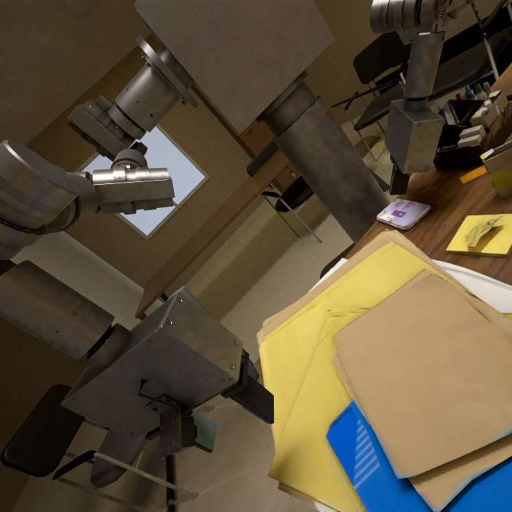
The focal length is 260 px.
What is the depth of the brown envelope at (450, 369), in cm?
25.7
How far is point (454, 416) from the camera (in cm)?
22.4
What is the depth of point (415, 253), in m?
0.414
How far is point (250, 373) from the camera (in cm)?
162.4
